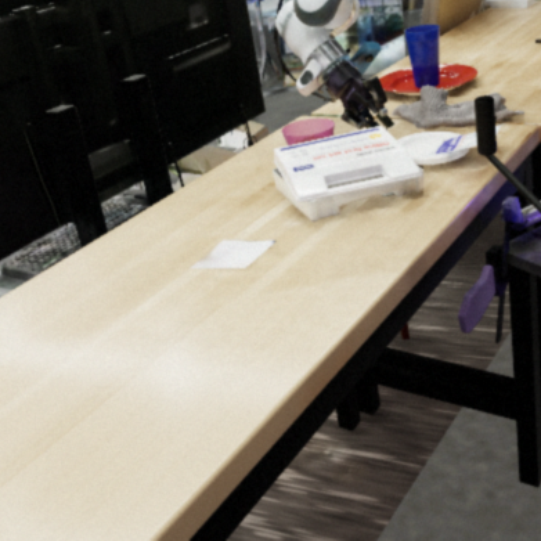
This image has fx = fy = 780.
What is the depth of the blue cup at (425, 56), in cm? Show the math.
Real size ≈ 7.5 cm
Edges: (409, 56), (439, 56)
Size in pixels = 439 - 409 = 30 px
Depth = focal length × real size / size in pixels = 780 × 7.5 / 30 = 195.0 cm
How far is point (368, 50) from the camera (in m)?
1.684
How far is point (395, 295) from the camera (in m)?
1.147
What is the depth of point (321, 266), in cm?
122.2
